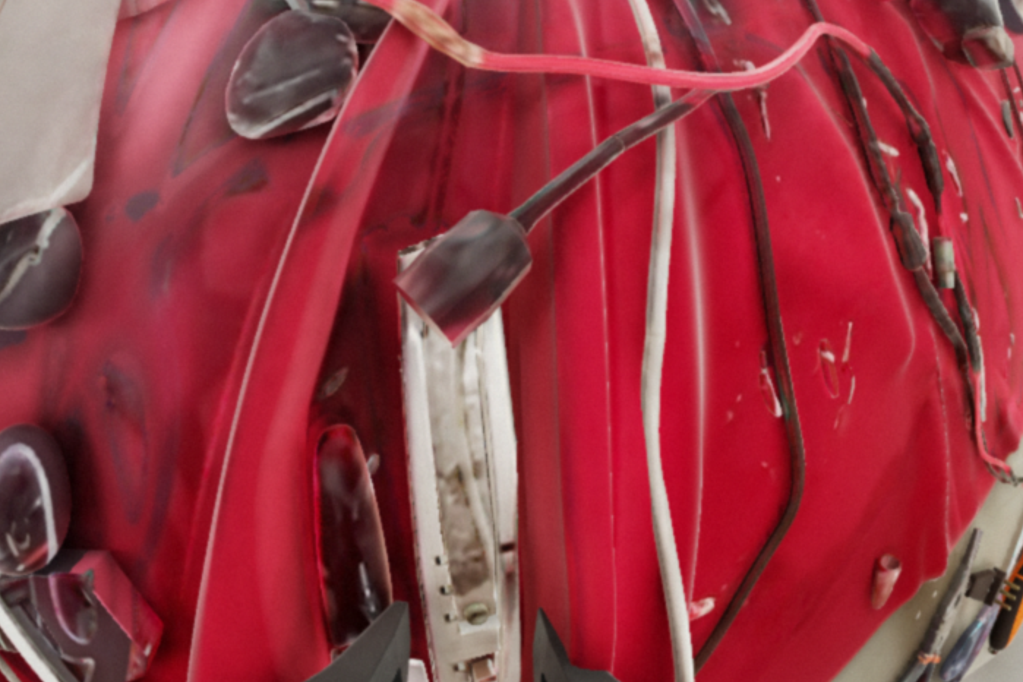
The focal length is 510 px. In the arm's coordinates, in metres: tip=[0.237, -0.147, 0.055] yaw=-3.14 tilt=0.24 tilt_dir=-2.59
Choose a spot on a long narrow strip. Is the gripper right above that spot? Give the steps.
Long narrow strip: pixel (474, 518)
Going straight down, the gripper lands at: (468, 613)
Error right in the picture ≈ 0.001 m
Error up in the picture ≈ 0.024 m
Picture right, in the arm's axes = (cos(yaw), sin(yaw)) = (cos(-3.14), sin(-3.14)) = (-1.000, -0.002)
Picture up, in the arm's axes = (-sin(yaw), cos(yaw)) = (0.002, -1.000)
Move = error right · picture right + error up · picture up = 0.001 · (-1.000, -0.002) + 0.024 · (0.002, -1.000) = (-0.001, -0.024) m
New position = tip + move = (0.237, -0.147) + (-0.001, -0.024) = (0.236, -0.171) m
Distance to move = √((-0.001)² + (-0.024)²) = 0.024 m
Lined up (within 0.02 m)? 0.024 ≥ 0.02, so no
